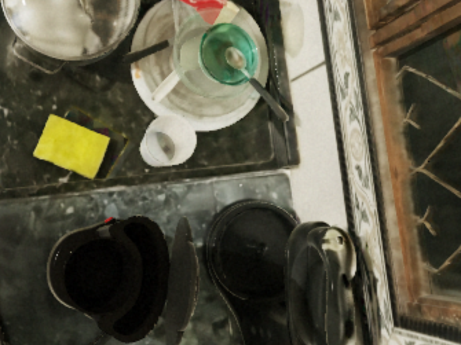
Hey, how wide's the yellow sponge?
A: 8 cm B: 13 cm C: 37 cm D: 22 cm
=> A
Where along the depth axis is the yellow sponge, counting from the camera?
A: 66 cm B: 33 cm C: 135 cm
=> C
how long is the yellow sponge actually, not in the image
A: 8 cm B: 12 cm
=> B
